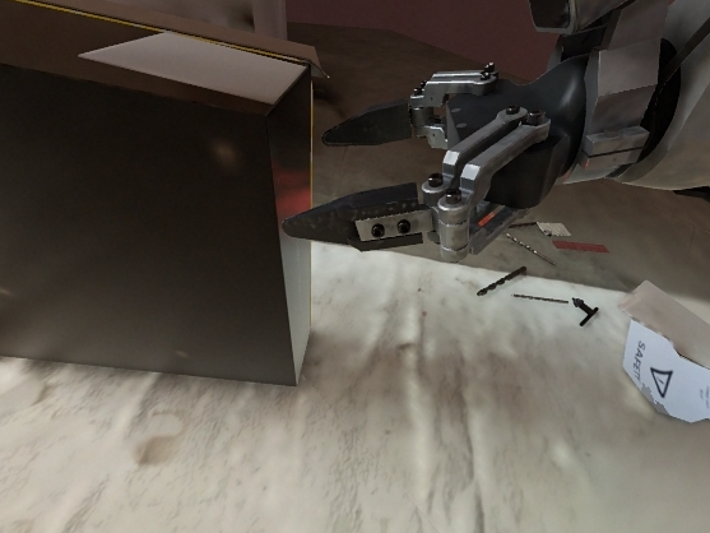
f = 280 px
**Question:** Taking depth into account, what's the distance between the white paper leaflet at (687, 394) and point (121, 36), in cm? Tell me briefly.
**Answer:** Straight-line distance, the white paper leaflet at (687, 394) to point (121, 36): 62.0cm.

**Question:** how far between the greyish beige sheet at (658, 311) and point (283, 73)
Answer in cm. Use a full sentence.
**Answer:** Between the greyish beige sheet at (658, 311) and point (283, 73), the distance is 60.2cm.

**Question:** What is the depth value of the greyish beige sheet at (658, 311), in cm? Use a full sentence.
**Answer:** The greyish beige sheet at (658, 311) lies at roughly 40.7cm from the camera.

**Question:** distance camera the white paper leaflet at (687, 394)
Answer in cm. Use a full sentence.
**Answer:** The image puts the white paper leaflet at (687, 394) at a depth of 30.3cm.

